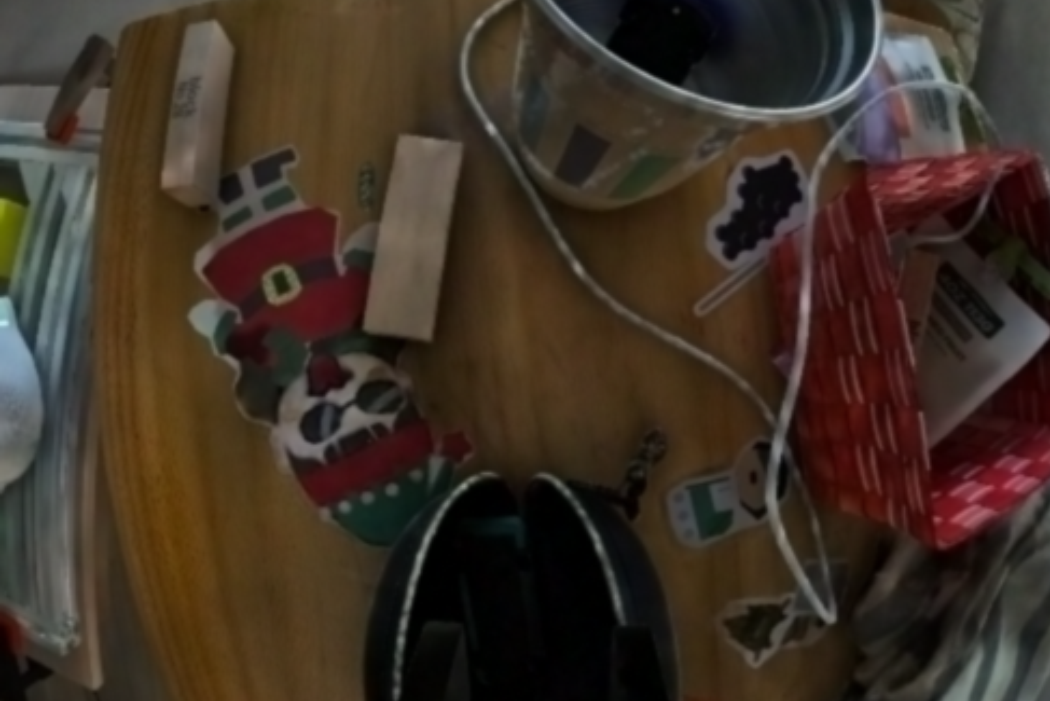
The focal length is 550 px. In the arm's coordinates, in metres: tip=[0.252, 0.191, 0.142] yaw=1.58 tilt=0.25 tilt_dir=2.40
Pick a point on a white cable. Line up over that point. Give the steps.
White cable: pixel (779, 443)
Spot straight below the gripper: (501, 537)
Gap right in the image ≈ 0.067 m
Gap up in the image ≈ 0.037 m
Image right, in the arm's axes = (cos(yaw), sin(yaw)) = (cos(1.58), sin(1.58)) = (-0.009, 1.000)
Image up, in the arm's axes = (-sin(yaw), cos(yaw)) = (-1.000, -0.009)
Move = gap right × image right + gap up × image up = 0.067 × (-0.009, 1.000) + 0.037 × (-1.000, -0.009) = (-0.038, 0.067) m
New position = tip + move = (0.252, 0.191) + (-0.038, 0.067) = (0.214, 0.258) m
Length of the move = √((-0.038)² + 0.067²) = 0.077 m
Lined up to begin with (within 0.02 m)? 0.077 ≥ 0.02, so no
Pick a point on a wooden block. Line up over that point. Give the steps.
Wooden block: pixel (419, 262)
Spot straight below the gripper: (501, 537)
Gap right in the image ≈ -0.028 m
Gap up in the image ≈ 0.096 m
Image right, in the arm's axes = (cos(yaw), sin(yaw)) = (cos(1.58), sin(1.58)) = (-0.009, 1.000)
Image up, in the arm's axes = (-sin(yaw), cos(yaw)) = (-1.000, -0.009)
Move = gap right × image right + gap up × image up = -0.028 × (-0.009, 1.000) + 0.096 × (-1.000, -0.009) = (-0.096, -0.029) m
New position = tip + move = (0.252, 0.191) + (-0.096, -0.029) = (0.156, 0.162) m
Length of the move = √((-0.096)² + (-0.029)²) = 0.100 m
Lined up to begin with (within 0.02 m)? 0.100 ≥ 0.02, so no
